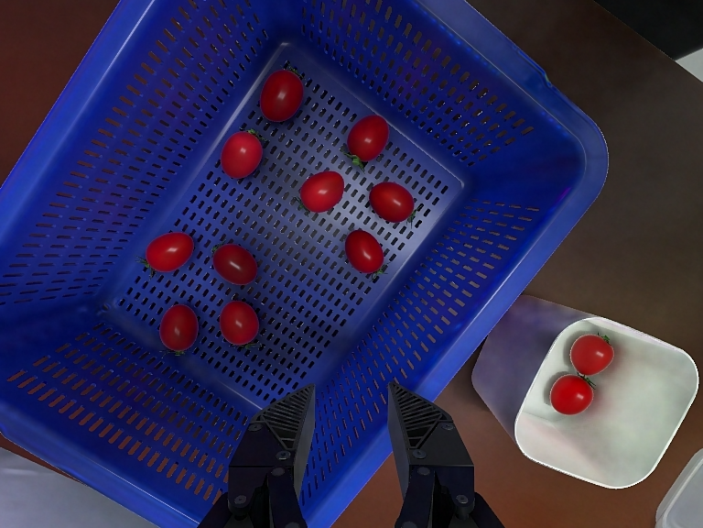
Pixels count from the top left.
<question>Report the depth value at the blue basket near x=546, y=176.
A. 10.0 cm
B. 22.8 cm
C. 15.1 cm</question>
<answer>B</answer>
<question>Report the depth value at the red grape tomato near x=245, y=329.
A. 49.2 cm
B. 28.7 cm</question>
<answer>B</answer>
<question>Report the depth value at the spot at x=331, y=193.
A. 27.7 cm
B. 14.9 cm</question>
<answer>A</answer>
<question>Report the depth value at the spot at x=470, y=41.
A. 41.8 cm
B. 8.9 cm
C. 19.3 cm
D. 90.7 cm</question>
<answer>C</answer>
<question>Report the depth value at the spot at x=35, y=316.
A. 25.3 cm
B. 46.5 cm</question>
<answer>A</answer>
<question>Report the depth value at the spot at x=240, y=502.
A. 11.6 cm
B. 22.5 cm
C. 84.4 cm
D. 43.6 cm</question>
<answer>A</answer>
